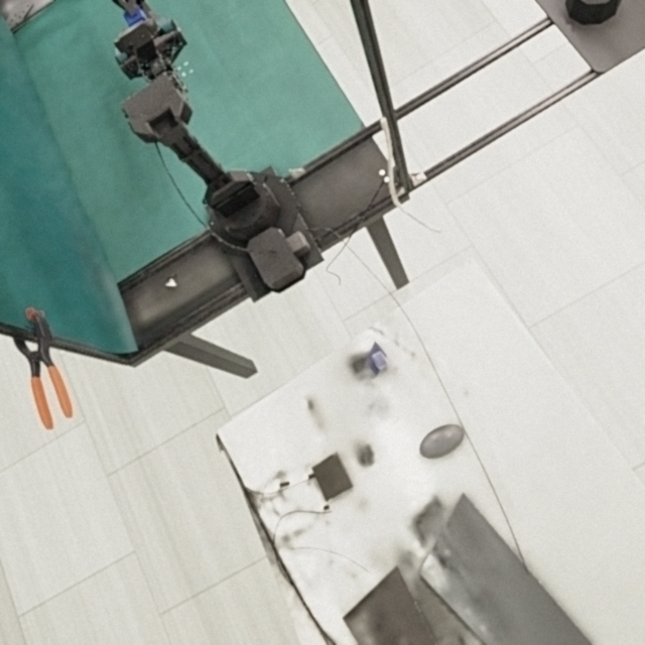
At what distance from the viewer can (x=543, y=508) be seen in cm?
117.0

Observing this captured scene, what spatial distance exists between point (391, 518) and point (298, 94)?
0.980 m

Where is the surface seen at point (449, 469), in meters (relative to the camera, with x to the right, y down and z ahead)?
(0.255, 0.294, 1.227)

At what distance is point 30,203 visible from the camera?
53.23 inches

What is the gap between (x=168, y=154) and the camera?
1506 mm

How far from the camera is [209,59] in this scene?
1.536m

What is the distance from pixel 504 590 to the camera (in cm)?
114.4

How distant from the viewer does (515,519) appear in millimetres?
1178

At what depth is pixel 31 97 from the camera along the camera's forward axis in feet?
5.316

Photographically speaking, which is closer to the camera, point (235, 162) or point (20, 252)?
point (20, 252)

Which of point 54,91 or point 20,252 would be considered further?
point 54,91

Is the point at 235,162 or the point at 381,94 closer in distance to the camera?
the point at 381,94

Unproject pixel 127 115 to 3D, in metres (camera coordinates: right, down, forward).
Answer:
(-0.313, -0.332, 0.983)

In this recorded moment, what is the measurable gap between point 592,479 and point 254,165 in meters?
0.985

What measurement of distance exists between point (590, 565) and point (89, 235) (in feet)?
4.257

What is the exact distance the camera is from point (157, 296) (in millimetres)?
1431

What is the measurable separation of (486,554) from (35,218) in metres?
1.165
